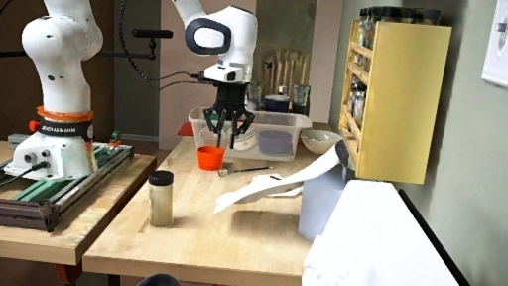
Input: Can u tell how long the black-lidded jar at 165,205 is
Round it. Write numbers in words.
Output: Nine centimetres
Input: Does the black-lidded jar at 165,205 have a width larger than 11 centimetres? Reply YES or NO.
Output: NO
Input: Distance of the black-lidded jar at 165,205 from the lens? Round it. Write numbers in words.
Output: Ninety centimetres
